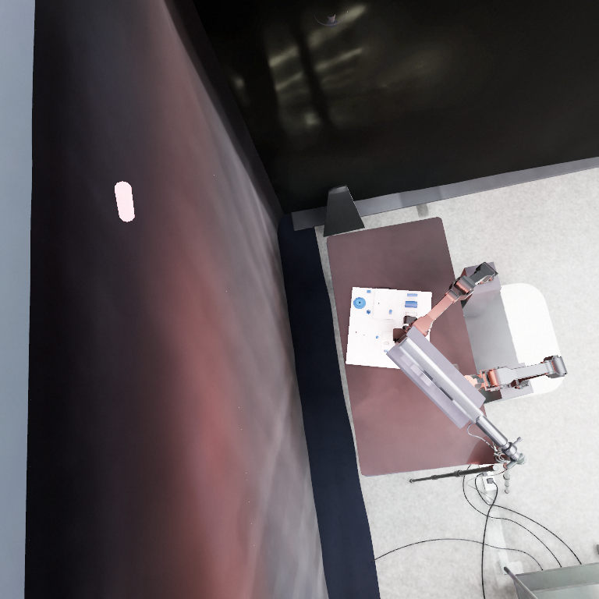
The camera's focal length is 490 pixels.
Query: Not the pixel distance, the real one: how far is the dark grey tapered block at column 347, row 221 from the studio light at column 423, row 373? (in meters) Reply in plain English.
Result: Approximately 1.85 m.
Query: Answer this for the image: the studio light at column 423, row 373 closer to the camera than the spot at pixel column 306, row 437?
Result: yes
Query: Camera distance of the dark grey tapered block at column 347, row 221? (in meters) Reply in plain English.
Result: It's 3.36 m away.
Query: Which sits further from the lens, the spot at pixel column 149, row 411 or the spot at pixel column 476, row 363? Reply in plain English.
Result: That would be the spot at pixel column 476, row 363.
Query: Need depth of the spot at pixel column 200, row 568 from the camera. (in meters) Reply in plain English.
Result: Roughly 1.12 m.
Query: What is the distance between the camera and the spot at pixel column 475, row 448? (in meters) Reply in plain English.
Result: Roughly 2.17 m from the viewpoint.
